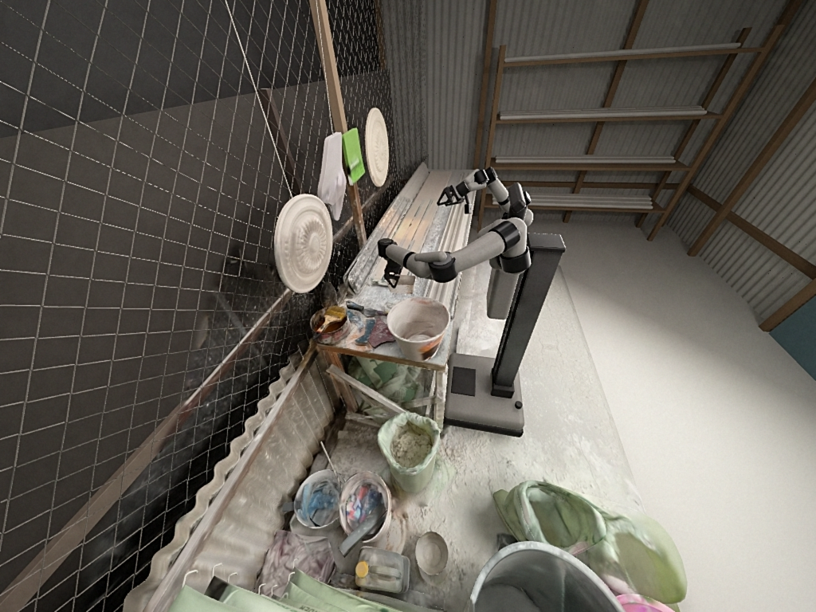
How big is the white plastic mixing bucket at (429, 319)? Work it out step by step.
True size ≈ 26.0 cm
Edges: (403, 352), (428, 297)
Size in the image = √((428 − 403)² + (352 − 297)²) = 60 px
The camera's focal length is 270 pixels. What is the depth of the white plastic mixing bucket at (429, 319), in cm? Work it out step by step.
Distance from the camera = focal length × true size ÷ size in the image = 270 × 26.0 ÷ 60 = 117.0 cm
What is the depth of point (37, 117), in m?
0.721
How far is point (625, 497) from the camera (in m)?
1.450
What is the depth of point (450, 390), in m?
1.731
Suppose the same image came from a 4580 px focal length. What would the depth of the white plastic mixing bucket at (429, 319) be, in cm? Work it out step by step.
Distance from the camera = focal length × true size ÷ size in the image = 4580 × 26.0 ÷ 60 = 1984.7 cm
